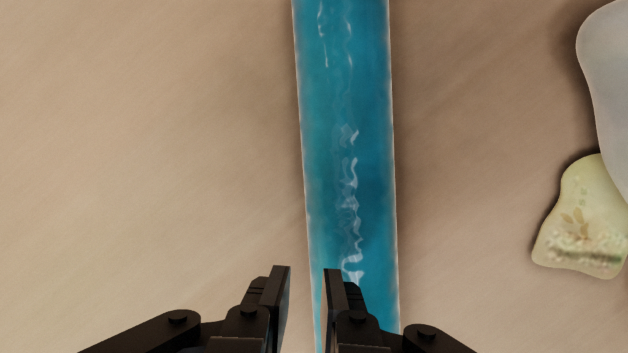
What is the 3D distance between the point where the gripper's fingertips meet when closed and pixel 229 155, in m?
0.098

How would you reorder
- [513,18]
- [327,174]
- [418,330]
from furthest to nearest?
[513,18] > [327,174] > [418,330]

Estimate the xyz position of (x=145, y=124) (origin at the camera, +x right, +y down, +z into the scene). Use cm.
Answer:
(-9.3, -2.9, 21.1)

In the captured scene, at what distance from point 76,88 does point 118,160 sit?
0.145ft

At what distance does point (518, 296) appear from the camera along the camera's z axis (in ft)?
0.733

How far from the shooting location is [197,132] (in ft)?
0.693

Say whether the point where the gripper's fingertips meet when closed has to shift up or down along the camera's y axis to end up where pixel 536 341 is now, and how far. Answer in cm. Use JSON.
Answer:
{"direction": "down", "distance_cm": 5.1}

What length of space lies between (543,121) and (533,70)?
0.092 feet

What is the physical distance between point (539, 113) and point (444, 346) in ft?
0.531

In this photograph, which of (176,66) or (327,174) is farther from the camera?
(176,66)

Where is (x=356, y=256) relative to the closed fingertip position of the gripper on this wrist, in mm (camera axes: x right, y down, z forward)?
(23, -11, 26)

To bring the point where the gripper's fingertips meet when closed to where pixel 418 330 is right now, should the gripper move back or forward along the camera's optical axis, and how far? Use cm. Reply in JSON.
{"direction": "back", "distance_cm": 4.5}

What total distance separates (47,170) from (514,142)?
26.0 cm

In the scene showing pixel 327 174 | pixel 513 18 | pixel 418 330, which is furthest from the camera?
pixel 513 18

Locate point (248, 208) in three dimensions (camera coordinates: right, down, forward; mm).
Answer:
(-37, 18, 217)

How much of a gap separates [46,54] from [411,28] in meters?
0.196

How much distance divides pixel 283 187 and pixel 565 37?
171 millimetres

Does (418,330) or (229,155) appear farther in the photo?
(229,155)

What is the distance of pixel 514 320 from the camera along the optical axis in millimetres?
226

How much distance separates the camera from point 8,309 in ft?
0.743

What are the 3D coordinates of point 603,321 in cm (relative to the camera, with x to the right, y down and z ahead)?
(17.0, 8.5, 22.5)

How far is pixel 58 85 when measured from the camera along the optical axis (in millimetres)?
208

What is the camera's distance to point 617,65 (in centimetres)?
17.0

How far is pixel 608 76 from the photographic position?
0.177 metres

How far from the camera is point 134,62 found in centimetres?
20.6

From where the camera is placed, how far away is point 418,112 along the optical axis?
20.9 centimetres

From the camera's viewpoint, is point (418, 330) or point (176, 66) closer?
point (418, 330)
